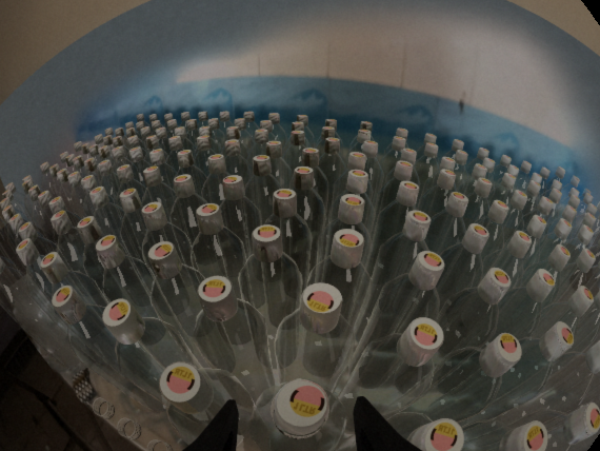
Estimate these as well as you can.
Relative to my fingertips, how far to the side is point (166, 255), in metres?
Around 0.113 m to the left.
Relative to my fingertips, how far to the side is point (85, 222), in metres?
Around 0.259 m to the left.
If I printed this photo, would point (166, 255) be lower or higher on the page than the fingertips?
In the photo, point (166, 255) appears higher than the fingertips.
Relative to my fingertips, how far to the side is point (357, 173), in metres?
Around 0.089 m to the right.
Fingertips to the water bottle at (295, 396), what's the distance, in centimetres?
The gap is 1.4 cm.
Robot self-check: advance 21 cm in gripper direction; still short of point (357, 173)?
Yes.
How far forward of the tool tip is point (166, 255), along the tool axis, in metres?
0.125 m from the fingertips.
